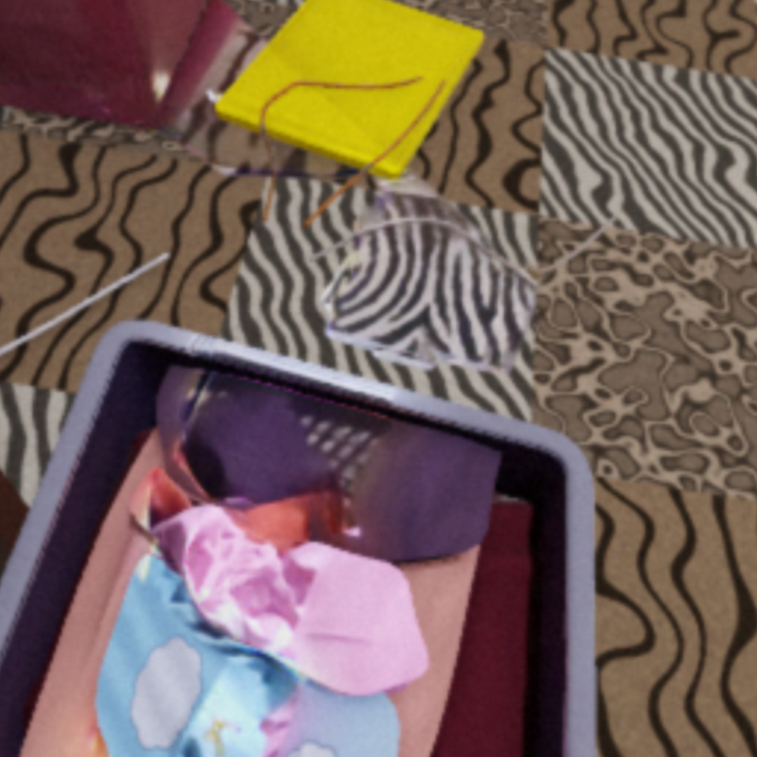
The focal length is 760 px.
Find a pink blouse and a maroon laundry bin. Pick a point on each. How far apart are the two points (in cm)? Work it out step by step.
Pink blouse: pixel (313, 608), depth ≈ 49.4 cm
Maroon laundry bin: pixel (60, 7), depth ≈ 92.3 cm
Difference across the image ≈ 72.7 cm
Depth difference = 92.3 - 49.4 = 42.9 cm
Total distance = √(difference across the image² + depth difference²) = √(72.7² + 42.9²) = 84.4 cm
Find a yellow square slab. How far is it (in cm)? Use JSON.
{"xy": [434, 45], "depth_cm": 120.7}
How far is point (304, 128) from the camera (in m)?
1.090
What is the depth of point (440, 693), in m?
0.552
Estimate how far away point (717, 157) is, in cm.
115.0
